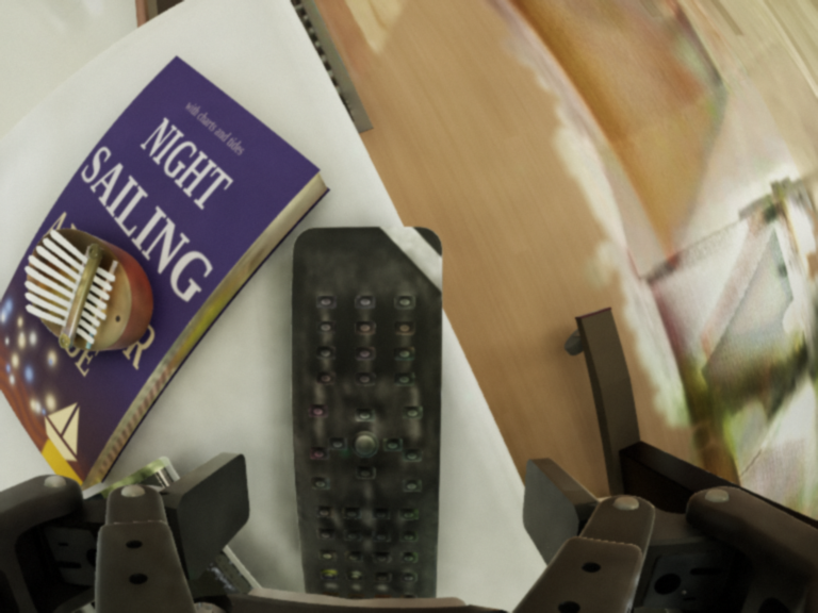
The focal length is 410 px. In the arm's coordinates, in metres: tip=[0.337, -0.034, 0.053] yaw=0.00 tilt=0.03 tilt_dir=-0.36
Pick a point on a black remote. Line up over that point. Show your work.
Black remote: pixel (392, 485)
Going straight down, the gripper lands at: (387, 458)
Error right in the image ≈ 0.002 m
Error up in the image ≈ -0.011 m
Image right, in the arm's axes = (cos(yaw), sin(yaw)) = (cos(0.00), sin(0.00)) = (1.000, 0.000)
Image up, in the arm's axes = (-sin(yaw), cos(yaw)) = (0.000, 1.000)
Move = error right * image right + error up * image up = 0.002 * (1.000, 0.000) + (-0.011) * (0.000, 1.000) = (0.002, -0.011) m
Goal = tip + move = (0.337, -0.034) + (0.002, -0.011) = (0.339, -0.045) m
Distance to move = sqrt(0.002^2 + (-0.011)^2) = 0.011 m
Lined up already (within 0.02 m)? 0.011 < 0.02, so yes
